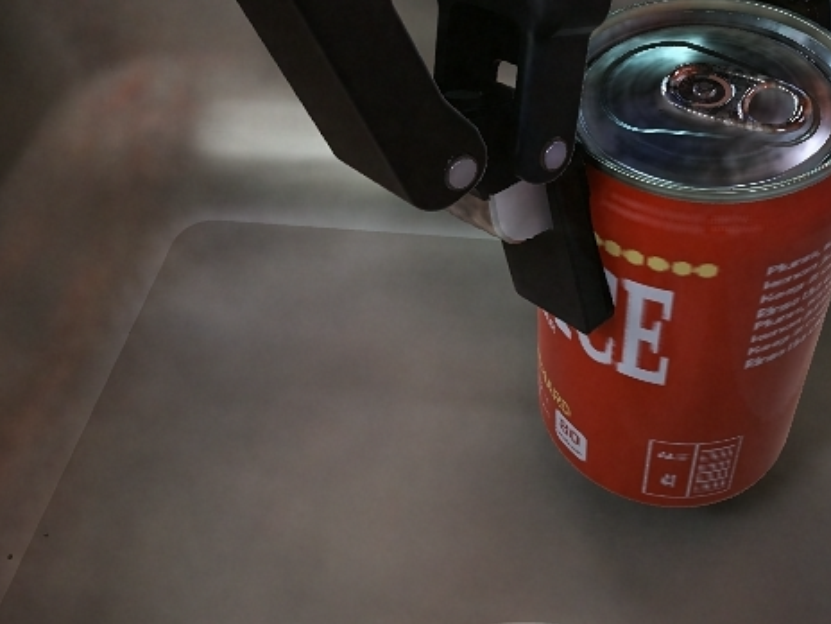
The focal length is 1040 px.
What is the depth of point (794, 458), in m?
0.250
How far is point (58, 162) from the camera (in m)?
0.344
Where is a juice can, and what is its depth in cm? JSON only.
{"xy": [674, 88], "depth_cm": 18.3}
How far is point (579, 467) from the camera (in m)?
0.239
